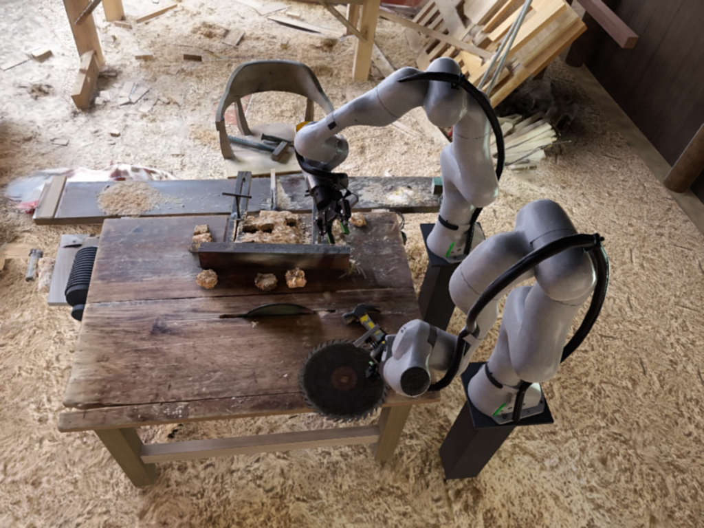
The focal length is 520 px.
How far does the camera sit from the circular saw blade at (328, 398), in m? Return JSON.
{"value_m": 1.52}
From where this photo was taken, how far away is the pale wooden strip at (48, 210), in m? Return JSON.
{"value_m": 2.03}
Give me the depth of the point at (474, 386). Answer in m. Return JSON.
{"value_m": 1.52}
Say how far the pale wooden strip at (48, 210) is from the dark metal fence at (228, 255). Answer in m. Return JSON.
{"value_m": 0.84}
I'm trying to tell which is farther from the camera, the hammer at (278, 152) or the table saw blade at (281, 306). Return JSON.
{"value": "hammer"}
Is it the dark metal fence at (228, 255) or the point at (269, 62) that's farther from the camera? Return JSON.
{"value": "point at (269, 62)"}
